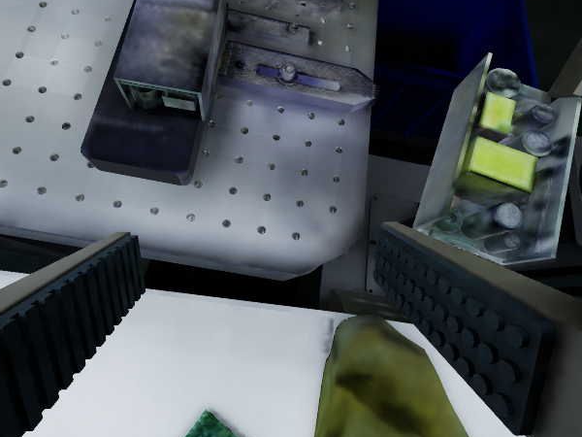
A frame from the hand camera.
**Question:** What's the physical length of the metal clamp bar at 280,84 in meters?
**Answer:** 0.130

**Question:** What's the minimum gripper opening that fits around the metal clamp bar at 280,84 in meters?
**Answer:** 0.037

**Question:** the depth at the metal clamp bar at 280,84 in meters?
**Answer:** 0.228

**Question:** Work out how far the metal bar at 286,34 is from the camera's viewpoint. (in meters)
**Answer:** 0.245

